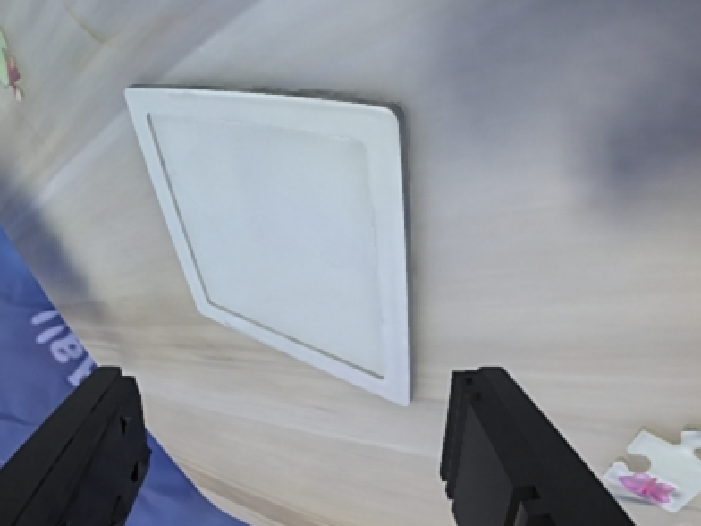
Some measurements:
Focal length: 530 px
Q: Estimate the camera's range to the spot at (630, 90). Answer in cm.
A: 8.9 centimeters
Q: Need the closer of the white puzzle board seen at (256, 244) and the spot at (38, 178) to the camera.
A: the white puzzle board seen at (256, 244)
Q: For this image, determine the depth of the spot at (476, 31). Answer in cm.
A: 10.1 centimeters
